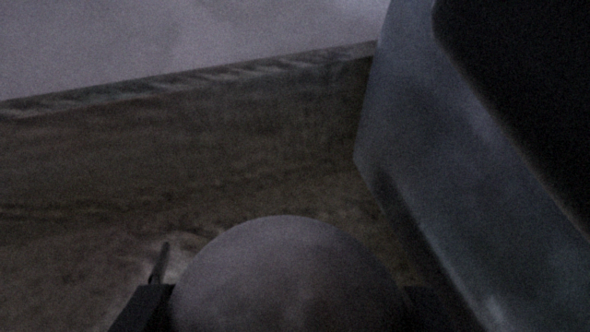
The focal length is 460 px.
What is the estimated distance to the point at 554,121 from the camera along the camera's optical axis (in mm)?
108

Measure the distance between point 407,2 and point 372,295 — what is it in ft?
0.609

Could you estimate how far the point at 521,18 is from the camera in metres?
0.125

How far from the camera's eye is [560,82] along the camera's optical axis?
0.358ft

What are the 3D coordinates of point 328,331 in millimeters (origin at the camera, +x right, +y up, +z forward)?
(6, -30, 85)

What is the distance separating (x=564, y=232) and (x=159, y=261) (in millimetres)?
168

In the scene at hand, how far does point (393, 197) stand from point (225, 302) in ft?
0.653

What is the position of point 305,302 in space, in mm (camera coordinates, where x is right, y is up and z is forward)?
(2, -26, 87)

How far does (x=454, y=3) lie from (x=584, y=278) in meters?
0.100

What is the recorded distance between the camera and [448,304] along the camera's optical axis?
0.768 feet

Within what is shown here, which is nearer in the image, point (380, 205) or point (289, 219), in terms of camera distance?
point (289, 219)

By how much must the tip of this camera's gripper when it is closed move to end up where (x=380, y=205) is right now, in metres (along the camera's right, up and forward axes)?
(0.056, 0.013, 0.177)

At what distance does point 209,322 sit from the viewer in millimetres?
89

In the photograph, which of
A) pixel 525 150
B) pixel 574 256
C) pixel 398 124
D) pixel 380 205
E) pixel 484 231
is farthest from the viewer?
pixel 380 205

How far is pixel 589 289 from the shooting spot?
152mm

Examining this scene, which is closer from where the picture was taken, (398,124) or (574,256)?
(574,256)

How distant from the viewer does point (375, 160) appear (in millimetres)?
290

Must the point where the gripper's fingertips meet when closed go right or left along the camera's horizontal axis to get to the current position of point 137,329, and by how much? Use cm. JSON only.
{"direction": "left", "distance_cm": 2.9}

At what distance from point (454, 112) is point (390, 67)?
60mm

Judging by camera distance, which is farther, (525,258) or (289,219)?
(525,258)

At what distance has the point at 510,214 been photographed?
182 mm

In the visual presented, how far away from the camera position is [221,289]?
91 millimetres

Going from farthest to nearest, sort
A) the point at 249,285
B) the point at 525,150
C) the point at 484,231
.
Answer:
1. the point at 484,231
2. the point at 525,150
3. the point at 249,285

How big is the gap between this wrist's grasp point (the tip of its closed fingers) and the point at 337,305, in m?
0.033

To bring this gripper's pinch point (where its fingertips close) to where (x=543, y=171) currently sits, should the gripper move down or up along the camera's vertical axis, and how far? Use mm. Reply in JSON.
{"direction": "up", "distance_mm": 36}

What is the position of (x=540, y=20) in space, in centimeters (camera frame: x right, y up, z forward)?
(6.4, 3.8, 12.1)

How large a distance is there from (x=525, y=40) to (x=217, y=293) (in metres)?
0.100
